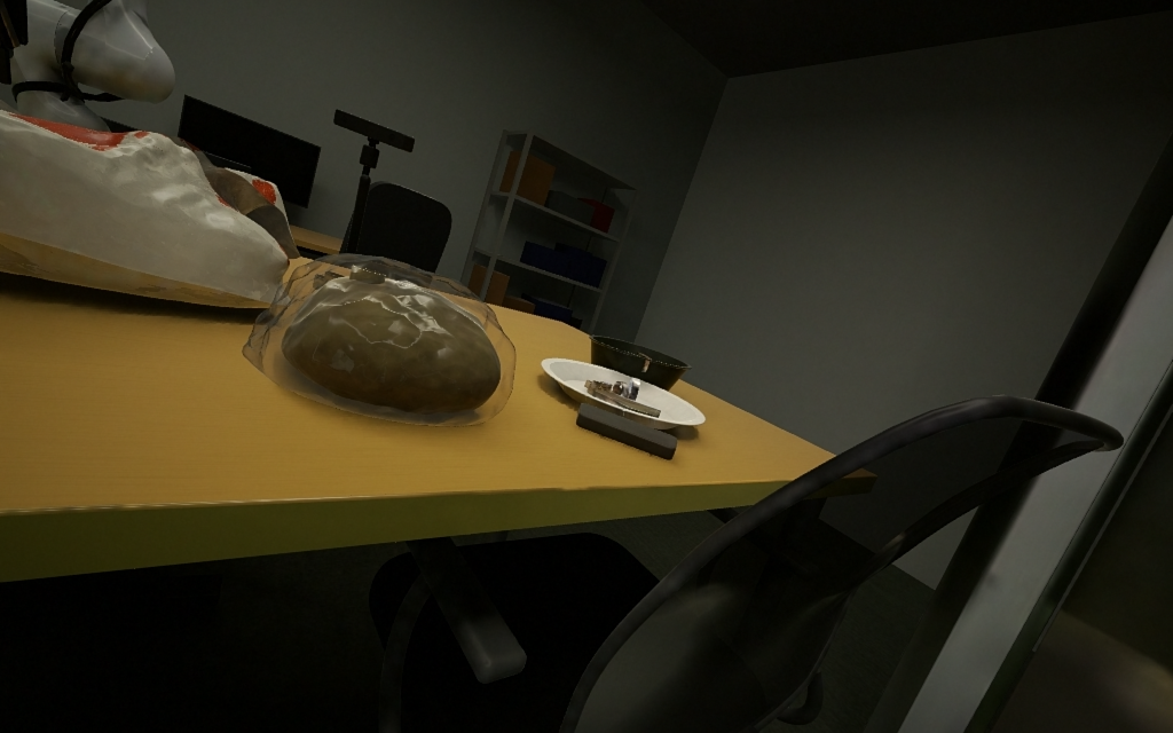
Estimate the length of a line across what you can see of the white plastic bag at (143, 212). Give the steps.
Real span ≈ 14.0 cm
Edges: (129, 294), (158, 134)
Apparent span = √((158 - 129)² + (294 - 134)²) = 163 px
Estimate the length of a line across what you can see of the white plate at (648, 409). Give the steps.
Real span ≈ 21.4 cm
Edges: (542, 367), (702, 423)
Apparent span = √((702 - 542)² + (423 - 367)²) = 170 px
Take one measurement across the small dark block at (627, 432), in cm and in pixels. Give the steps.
Real span ≈ 10.6 cm
Edges: (577, 413), (675, 450)
Apparent span = √((675 - 577)² + (450 - 413)²) = 105 px
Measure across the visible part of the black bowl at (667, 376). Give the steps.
Real span ≈ 15.4 cm
Edges: (591, 345), (680, 377)
Apparent span = √((680 - 591)² + (377 - 345)²) = 95 px
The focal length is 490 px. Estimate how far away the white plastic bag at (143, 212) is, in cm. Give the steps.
Distance = focal length · real span / apparent span = 490 · 14.0 / 163 = 42.1 cm
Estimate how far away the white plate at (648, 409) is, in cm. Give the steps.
Distance = focal length · real span / apparent span = 490 · 21.4 / 170 = 61.7 cm
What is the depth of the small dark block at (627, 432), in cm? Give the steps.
Distance = focal length · real span / apparent span = 490 · 10.6 / 105 = 49.5 cm
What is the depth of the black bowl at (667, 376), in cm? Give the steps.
Distance = focal length · real span / apparent span = 490 · 15.4 / 95 = 79.4 cm
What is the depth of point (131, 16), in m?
0.81
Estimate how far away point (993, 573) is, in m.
1.07
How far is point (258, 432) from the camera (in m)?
0.29
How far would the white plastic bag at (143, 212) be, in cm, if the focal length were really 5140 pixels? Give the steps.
Distance = focal length · real span / apparent span = 5140 · 14.0 / 163 = 441.5 cm
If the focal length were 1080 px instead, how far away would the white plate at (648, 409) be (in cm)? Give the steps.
Distance = focal length · real span / apparent span = 1080 · 21.4 / 170 = 136.0 cm
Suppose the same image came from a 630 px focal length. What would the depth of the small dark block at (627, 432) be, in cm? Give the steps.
Distance = focal length · real span / apparent span = 630 · 10.6 / 105 = 63.6 cm
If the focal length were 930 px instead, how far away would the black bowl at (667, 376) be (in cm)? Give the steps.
Distance = focal length · real span / apparent span = 930 · 15.4 / 95 = 150.8 cm
